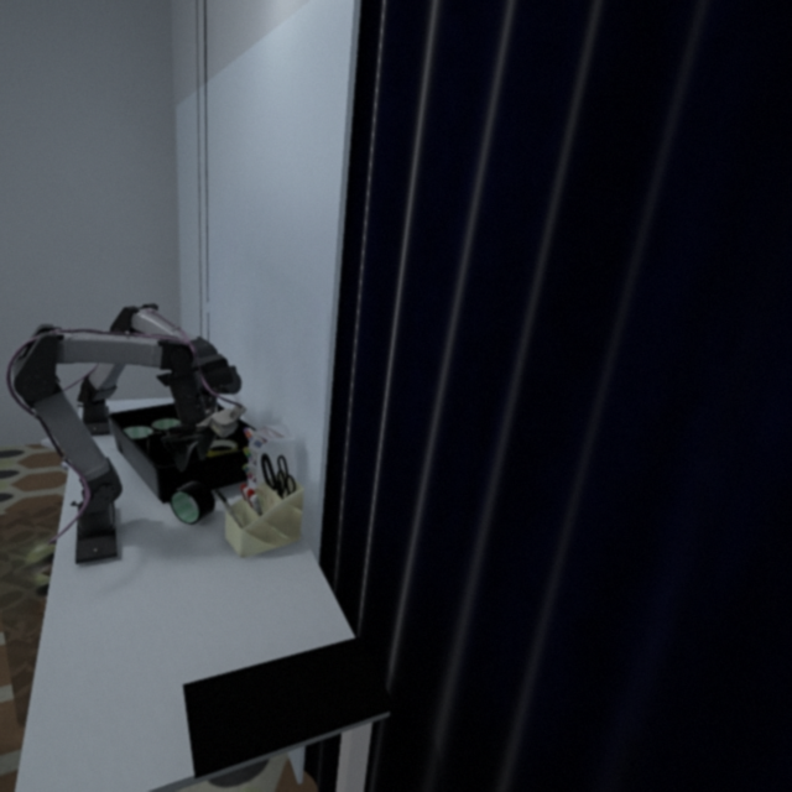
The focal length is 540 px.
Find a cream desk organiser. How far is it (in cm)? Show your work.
Position in the image: (267, 530)
Opposite edges: (225, 529), (302, 504)
Size in the image = sqrt((302 - 225)^2 + (529 - 504)^2) = 81 px
True size: about 17.6 cm
Distance = focal length * true size / size in the image = 540 * 17.6 / 81 = 117.3 cm
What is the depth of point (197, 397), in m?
1.153
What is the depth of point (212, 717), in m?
0.788
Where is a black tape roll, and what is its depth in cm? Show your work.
Position in the image: (187, 509)
Opposite edges: (173, 512), (212, 493)
Size in the image = sqrt((212 - 173)^2 + (512 - 493)^2) = 43 px
True size: about 10.1 cm
Distance = focal length * true size / size in the image = 540 * 10.1 / 43 = 126.8 cm
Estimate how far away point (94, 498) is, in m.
1.091
